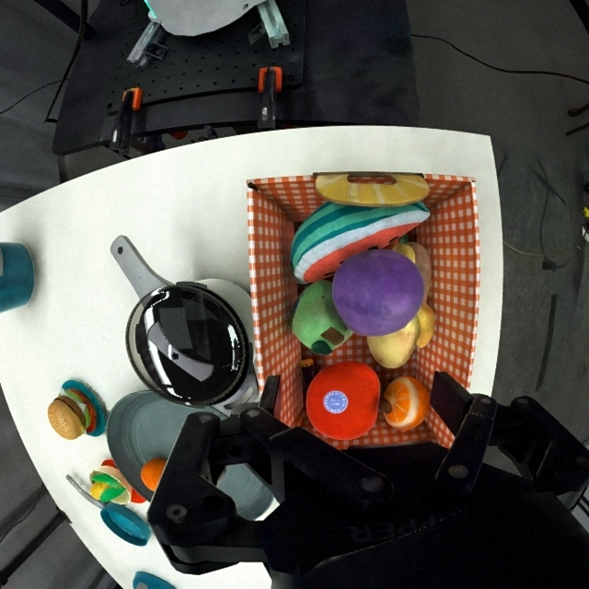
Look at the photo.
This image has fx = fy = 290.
(1) What's the z-distance of the purple round toy at (367, 279) from the camera?
1: 396 millimeters
2: 183 millimeters
3: 39 millimeters
4: 84 millimeters
Solution: 2
(2) What is the depth value of the teal frying pan at (111, 517)?
1: 189 millimeters
2: 404 millimeters
Solution: 2
(3) Pick the farther one: the yellow toy corn at (107, 489) or the halved orange toy at (402, 402).
1: the halved orange toy
2: the yellow toy corn
Solution: 2
(4) How far is the purple round toy at (367, 279) away from pixel (126, 508)?
1: 271 millimeters
2: 594 millimeters
Solution: 2
(5) Measure the straight-line distance from the red tomato at (352, 411) to the teal frying pan at (111, 517).
1: 601 millimeters
2: 843 millimeters
Solution: 1
(6) Please report the distance between the lens and pixel (134, 501).
1: 2490 millimeters
2: 372 millimeters
3: 701 millimeters
4: 1321 millimeters
Solution: 2
(7) At what distance from the camera does the toy burger top bun at (72, 431) appear?
1: 512 millimeters
2: 174 millimeters
3: 298 millimeters
Solution: 3
